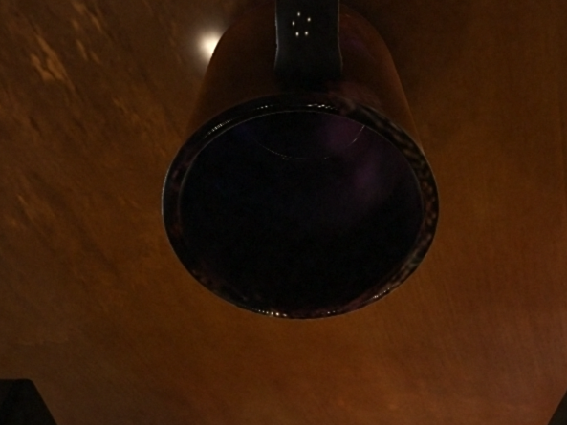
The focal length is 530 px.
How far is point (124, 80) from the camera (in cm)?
22.8
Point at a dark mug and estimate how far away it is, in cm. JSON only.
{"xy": [271, 155], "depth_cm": 24.7}
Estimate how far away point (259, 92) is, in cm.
13.8
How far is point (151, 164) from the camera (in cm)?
25.5
